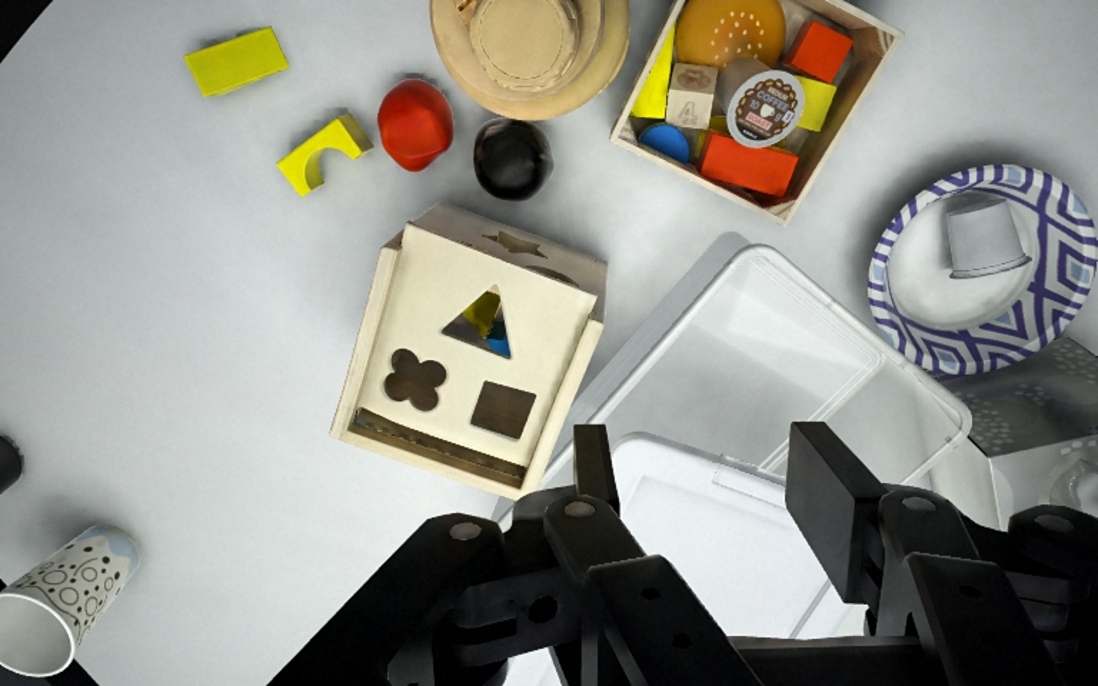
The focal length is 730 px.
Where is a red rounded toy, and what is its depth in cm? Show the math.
Location: (422, 137)
Endpoints: (386, 94), (444, 152)
Size in the image = sqrt((444 - 386)^2 + (152 - 94)^2) = 82 px
Physical size: about 5.6 cm
Depth = focal length * physical size / size in the image = 730 * 5.6 / 82 = 49.9 cm
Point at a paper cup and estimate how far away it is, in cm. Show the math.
Location: (73, 583)
Endpoints: (27, 572), (97, 621)
Size in the image = sqrt((97 - 27)^2 + (621 - 572)^2) = 85 px
Physical size: about 7.1 cm
Depth = focal length * physical size / size in the image = 730 * 7.1 / 85 = 61.0 cm
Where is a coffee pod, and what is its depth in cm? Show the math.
Location: (741, 85)
Endpoints: (739, 142), (771, 68)
Size in the image = sqrt((771 - 739)^2 + (142 - 68)^2) = 81 px
Physical size: about 4.8 cm
Depth = focal length * physical size / size in the image = 730 * 4.8 / 81 = 43.3 cm
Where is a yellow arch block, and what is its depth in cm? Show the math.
Location: (305, 166)
Endpoints: (289, 180), (361, 128)
Size in the image = sqrt((361 - 289)^2 + (180 - 128)^2) = 89 px
Physical size: about 6.5 cm
Depth = focal length * physical size / size in the image = 730 * 6.5 / 89 = 53.3 cm
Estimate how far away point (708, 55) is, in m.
0.488
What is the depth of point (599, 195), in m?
0.549
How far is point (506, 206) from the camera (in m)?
0.558
